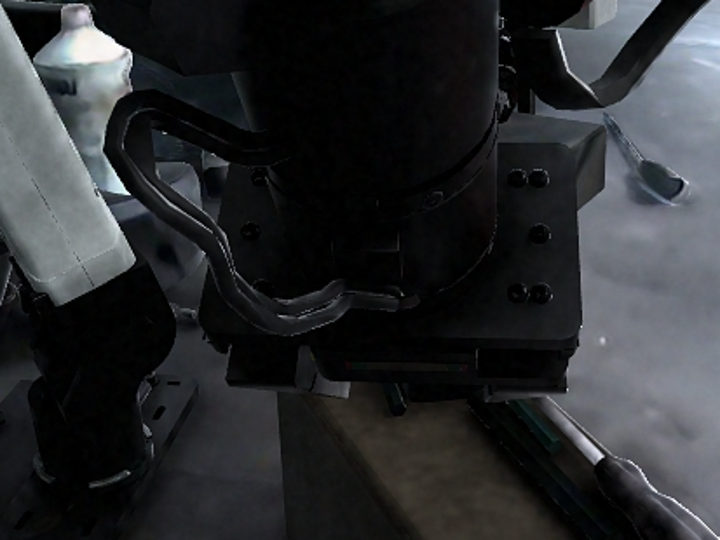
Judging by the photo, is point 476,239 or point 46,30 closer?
point 476,239

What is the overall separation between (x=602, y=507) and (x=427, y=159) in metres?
0.240

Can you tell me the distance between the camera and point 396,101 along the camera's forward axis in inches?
6.52

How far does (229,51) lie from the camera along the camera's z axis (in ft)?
0.503

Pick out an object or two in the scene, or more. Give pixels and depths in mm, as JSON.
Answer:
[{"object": "dark hexagonal bar", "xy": [534, 460], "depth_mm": 383}]

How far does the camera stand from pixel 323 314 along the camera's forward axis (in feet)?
0.620

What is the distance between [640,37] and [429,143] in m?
0.068

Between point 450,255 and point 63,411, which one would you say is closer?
point 450,255

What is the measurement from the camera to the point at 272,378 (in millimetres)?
261

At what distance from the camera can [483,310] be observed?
234 millimetres

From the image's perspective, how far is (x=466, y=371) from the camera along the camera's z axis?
244mm

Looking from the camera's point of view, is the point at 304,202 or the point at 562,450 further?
the point at 562,450

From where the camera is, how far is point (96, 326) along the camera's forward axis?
1.655ft

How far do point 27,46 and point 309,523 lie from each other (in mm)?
745

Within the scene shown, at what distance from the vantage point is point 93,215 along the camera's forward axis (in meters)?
0.486

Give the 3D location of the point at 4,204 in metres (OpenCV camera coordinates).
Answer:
(-0.178, -0.033, 0.463)

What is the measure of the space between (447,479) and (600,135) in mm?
239

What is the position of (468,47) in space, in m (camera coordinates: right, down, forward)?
(0.020, -0.041, 0.165)
